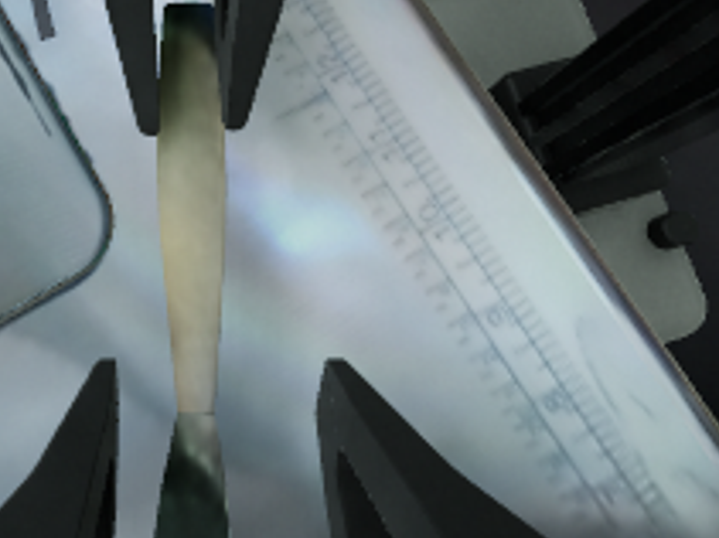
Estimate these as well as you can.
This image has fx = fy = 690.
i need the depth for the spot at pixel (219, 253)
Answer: 122 millimeters, roughly.
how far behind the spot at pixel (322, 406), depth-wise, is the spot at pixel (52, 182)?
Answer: About 48 millimeters further away.
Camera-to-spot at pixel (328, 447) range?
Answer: It's 118 millimeters away.
